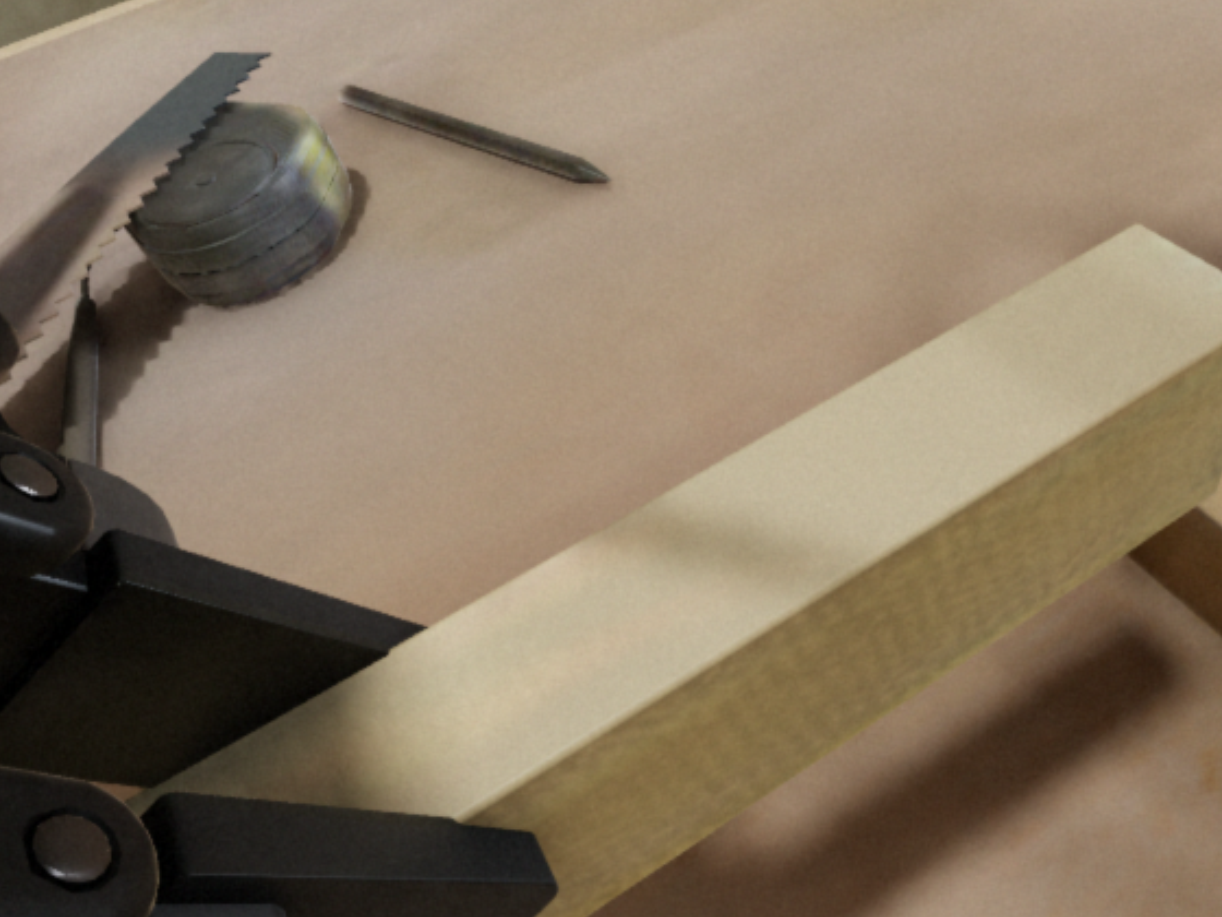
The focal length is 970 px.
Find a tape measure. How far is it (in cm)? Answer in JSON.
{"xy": [230, 219], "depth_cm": 28.4}
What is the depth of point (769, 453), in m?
0.11
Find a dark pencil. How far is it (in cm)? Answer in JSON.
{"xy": [559, 162], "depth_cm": 31.8}
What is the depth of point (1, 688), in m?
0.08
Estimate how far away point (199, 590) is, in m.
0.08
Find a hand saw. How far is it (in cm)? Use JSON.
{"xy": [114, 175], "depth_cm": 30.0}
